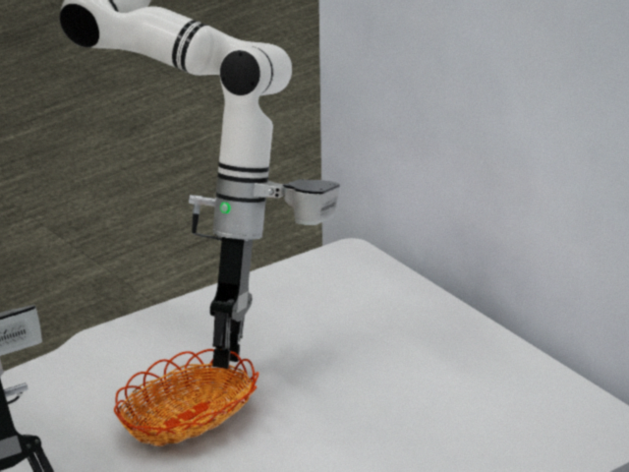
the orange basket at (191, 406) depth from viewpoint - 3.46 metres
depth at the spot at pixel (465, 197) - 3.64 metres
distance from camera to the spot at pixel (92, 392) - 3.50 metres
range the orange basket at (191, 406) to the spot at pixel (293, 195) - 0.27 metres
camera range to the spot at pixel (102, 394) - 3.49 metres
